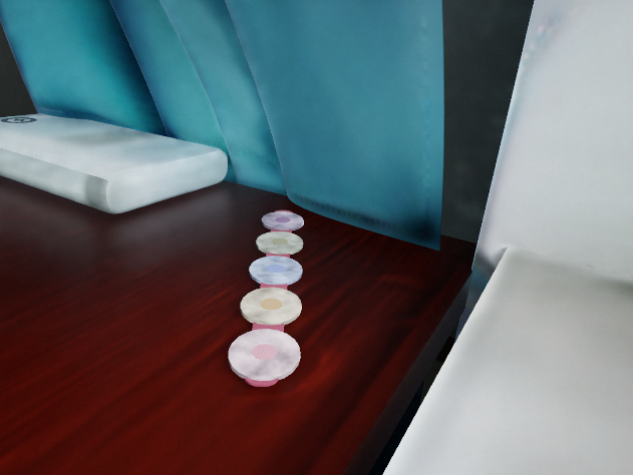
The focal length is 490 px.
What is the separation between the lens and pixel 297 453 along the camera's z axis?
4.02 inches

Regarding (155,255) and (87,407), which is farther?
(155,255)

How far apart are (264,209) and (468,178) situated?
3.355ft

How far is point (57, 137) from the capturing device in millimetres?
261

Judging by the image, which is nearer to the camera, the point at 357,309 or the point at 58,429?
the point at 58,429

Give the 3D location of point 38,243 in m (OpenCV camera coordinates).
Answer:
(-0.107, 0.002, 0.188)

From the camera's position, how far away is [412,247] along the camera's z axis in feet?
0.680

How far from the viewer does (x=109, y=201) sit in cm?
21.0

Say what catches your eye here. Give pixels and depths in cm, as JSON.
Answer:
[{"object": "white power bank", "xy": [33, 155], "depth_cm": 23.2}]

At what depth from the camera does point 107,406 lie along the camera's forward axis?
0.111 m

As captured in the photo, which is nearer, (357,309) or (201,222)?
(357,309)

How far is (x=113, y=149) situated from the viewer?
24.5 centimetres

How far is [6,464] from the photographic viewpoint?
3.75 inches

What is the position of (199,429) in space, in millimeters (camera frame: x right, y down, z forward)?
(-26, 42, 106)

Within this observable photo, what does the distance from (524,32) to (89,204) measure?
1.053 m

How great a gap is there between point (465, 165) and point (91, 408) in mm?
1153

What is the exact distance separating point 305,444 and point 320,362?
0.029m

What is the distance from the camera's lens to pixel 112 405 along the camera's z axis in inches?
4.39
